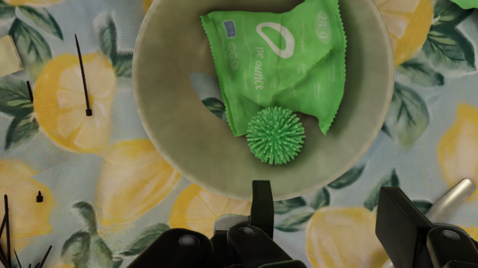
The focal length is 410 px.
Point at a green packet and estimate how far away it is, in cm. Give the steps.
Pixel: (308, 69)
Endpoints: (219, 82), (344, 62)
Span in the image = √((344 − 219)² + (82 − 62)²) = 127 px
Real span ≈ 8.2 cm
Distance from the camera = focal length × real span ÷ span in the image = 410 × 8.2 ÷ 127 = 26.5 cm
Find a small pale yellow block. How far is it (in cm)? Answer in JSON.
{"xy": [6, 53], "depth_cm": 28.5}
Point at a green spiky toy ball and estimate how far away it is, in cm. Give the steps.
Pixel: (267, 144)
Endpoints: (247, 140), (304, 130)
Span in the image = √((304 − 247)² + (140 − 130)²) = 58 px
Real span ≈ 3.7 cm
Distance from the camera = focal length × real span ÷ span in the image = 410 × 3.7 ÷ 58 = 26.2 cm
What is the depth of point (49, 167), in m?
0.307
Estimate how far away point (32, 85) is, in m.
0.295
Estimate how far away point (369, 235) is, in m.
0.324
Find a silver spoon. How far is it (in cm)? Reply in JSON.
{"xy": [442, 212], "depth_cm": 31.3}
